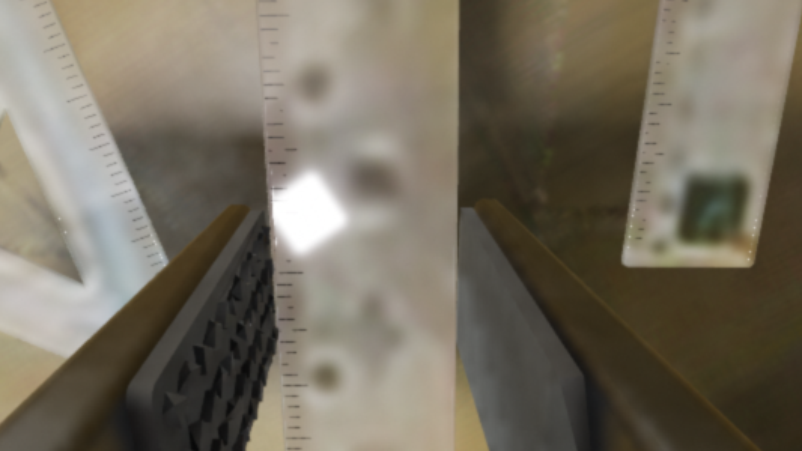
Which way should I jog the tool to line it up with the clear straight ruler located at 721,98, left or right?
right
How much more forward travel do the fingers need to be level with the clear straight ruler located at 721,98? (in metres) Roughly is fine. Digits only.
0.03
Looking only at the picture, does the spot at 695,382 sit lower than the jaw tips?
yes
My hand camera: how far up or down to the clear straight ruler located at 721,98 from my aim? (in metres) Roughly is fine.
up by 0.03
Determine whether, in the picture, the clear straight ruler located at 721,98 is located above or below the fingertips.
above
